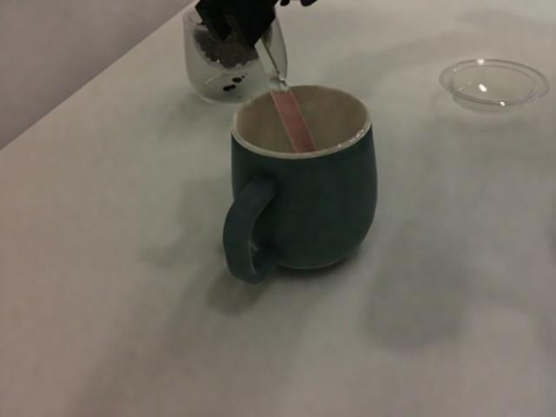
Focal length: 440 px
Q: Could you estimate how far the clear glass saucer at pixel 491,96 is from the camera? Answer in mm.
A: Around 416 millimetres.
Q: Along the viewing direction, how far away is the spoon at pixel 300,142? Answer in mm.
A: Around 255 millimetres.
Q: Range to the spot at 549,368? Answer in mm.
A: Around 217 millimetres.
